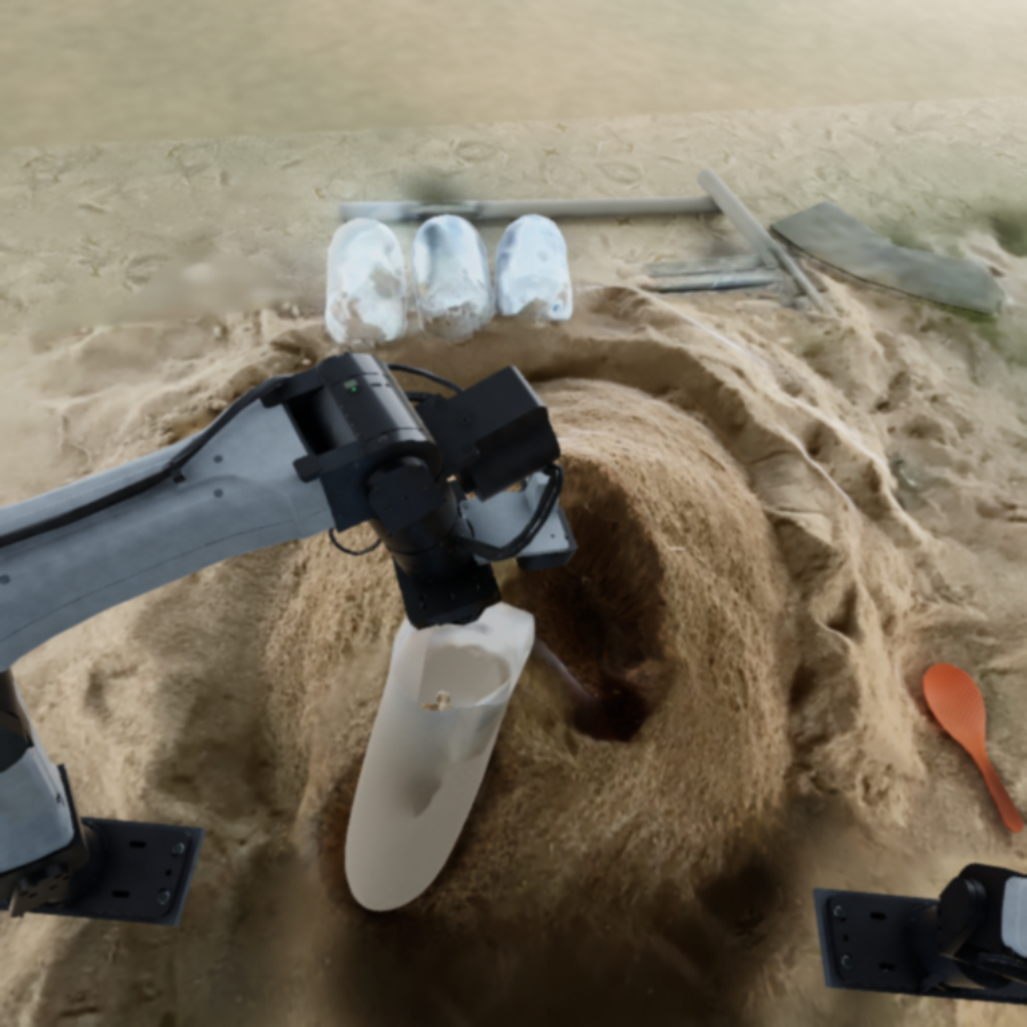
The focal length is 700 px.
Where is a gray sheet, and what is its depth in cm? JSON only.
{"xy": [887, 260], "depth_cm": 143.6}
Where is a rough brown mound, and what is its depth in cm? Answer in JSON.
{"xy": [712, 609], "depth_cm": 81.6}
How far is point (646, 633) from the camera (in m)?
0.80
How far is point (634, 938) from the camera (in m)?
0.73
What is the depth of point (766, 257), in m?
1.37
